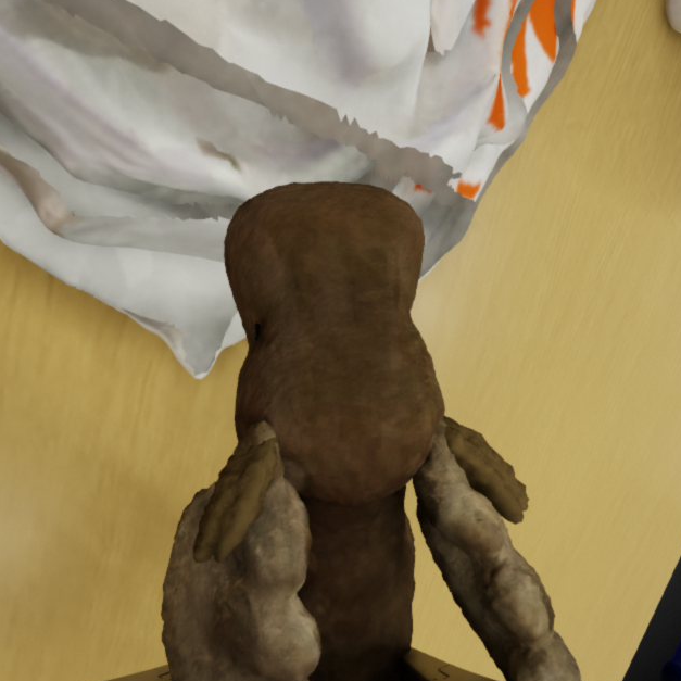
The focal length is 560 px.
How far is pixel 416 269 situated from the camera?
0.13 metres

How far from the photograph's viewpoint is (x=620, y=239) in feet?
1.21

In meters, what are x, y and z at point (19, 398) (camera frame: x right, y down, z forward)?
(-0.133, 0.024, 0.237)

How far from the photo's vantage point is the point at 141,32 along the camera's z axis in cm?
21.0

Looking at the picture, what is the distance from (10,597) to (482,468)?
0.25 m

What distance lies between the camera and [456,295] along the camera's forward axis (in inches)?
12.70

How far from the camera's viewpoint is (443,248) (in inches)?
10.96

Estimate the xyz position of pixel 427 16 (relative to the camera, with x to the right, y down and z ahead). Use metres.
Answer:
(0.024, -0.088, 0.151)

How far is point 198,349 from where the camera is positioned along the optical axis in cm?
22.9

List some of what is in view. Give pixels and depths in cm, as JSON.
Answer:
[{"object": "brown stuffed toy", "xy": [288, 610], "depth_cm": 10.5}]

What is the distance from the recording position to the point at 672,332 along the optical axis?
43.5 centimetres

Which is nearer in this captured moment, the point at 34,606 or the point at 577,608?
the point at 34,606

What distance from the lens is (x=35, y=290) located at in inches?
8.89

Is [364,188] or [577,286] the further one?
[577,286]

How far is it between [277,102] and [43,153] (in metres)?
0.10

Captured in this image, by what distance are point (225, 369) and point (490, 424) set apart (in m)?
0.19

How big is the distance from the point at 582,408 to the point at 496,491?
0.33m

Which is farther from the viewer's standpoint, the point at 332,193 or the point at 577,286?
the point at 577,286
